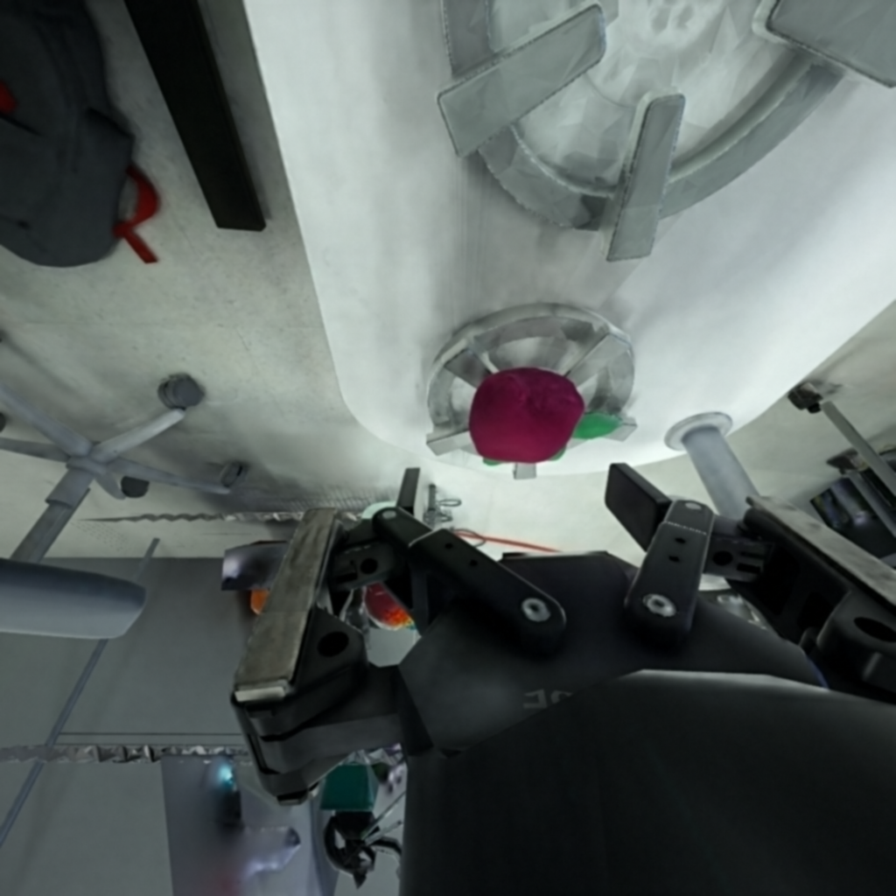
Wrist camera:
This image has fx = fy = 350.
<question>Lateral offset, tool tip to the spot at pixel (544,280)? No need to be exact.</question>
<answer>2cm right</answer>
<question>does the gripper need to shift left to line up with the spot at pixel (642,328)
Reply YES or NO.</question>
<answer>NO</answer>
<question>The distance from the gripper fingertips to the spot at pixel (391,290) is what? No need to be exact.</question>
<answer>11cm</answer>
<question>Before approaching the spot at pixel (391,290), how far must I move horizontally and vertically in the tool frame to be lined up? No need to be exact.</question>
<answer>6cm left, 8cm up</answer>
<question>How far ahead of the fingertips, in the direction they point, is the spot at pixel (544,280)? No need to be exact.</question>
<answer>4cm</answer>
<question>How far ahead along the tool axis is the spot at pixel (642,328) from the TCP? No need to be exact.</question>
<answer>5cm</answer>
